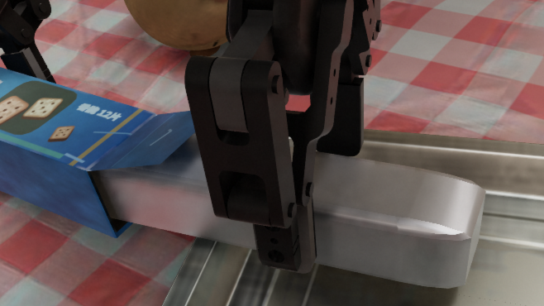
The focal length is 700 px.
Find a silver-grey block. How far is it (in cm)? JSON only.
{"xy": [414, 249], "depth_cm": 27.2}
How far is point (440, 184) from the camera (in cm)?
27.9
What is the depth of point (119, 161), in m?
0.31
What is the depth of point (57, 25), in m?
0.56
